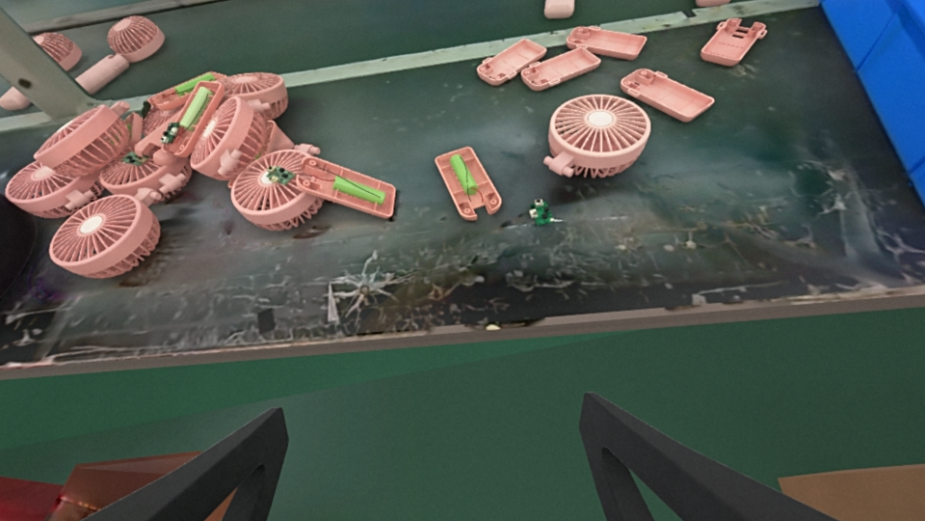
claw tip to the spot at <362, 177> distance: 12.1 inches.
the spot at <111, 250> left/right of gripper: Left.
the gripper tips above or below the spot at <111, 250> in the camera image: Below.
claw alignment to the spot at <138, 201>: Left: 12.0 inches / up: 0.2 inches.
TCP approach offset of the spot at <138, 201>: 11.6 inches.
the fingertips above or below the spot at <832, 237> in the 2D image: Below.
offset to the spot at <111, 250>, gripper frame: Left: 12.0 inches / down: 1.2 inches / forward: 9.7 inches.
